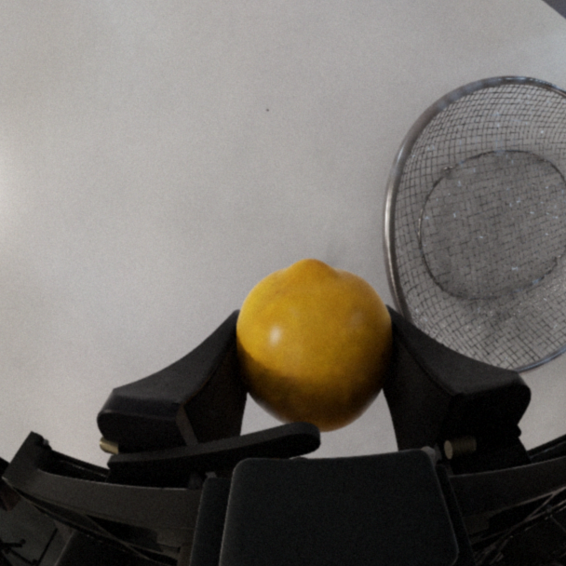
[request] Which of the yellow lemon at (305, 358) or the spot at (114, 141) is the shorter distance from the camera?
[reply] The yellow lemon at (305, 358).
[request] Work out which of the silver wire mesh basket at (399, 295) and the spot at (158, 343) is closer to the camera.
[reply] The silver wire mesh basket at (399, 295).
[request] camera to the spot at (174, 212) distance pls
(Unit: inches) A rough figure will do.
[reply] 8 inches.
